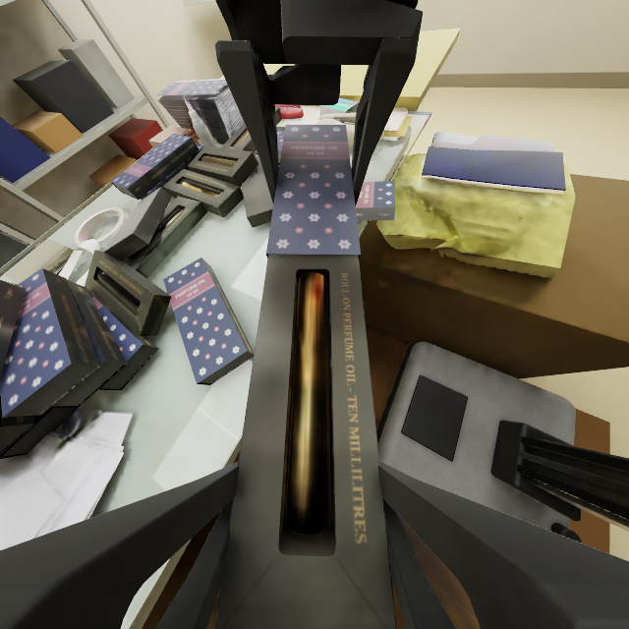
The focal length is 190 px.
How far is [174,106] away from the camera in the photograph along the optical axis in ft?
1.308

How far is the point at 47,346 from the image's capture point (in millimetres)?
176

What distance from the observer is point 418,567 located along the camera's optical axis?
0.059 metres

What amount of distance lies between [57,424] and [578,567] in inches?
15.59

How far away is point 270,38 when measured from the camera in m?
0.123

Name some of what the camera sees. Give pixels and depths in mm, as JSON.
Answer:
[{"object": "gold bottle", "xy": [313, 357], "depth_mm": 94}, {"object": "blue floral sleeve", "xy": [316, 175], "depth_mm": 151}, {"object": "packed box", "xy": [94, 319], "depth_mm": 228}, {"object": "blue floral box", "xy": [215, 345], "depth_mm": 207}]

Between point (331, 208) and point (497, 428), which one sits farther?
point (497, 428)

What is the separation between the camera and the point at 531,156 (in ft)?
1.170

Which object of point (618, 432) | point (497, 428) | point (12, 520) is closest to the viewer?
point (12, 520)

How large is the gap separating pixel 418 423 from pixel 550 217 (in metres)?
0.594

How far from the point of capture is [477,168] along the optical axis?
1.182 feet

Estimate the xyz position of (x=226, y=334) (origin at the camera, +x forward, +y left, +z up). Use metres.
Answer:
(0.211, 0.099, -0.023)

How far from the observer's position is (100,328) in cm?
22.3

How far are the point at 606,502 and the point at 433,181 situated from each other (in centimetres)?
63.4

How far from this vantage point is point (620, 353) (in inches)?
16.21

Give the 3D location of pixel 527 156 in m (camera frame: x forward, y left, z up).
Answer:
(0.358, -0.407, 0.302)

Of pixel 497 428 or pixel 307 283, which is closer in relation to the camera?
pixel 307 283

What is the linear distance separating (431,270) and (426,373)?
36.1 cm
